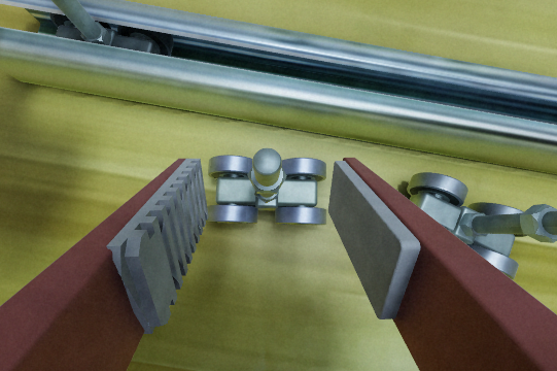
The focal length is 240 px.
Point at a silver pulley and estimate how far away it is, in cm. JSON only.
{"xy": [266, 183], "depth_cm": 10.2}
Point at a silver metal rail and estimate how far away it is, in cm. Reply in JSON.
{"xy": [313, 67], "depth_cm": 18.9}
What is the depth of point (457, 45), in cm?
20.4
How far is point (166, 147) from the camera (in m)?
0.183
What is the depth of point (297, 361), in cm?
16.7
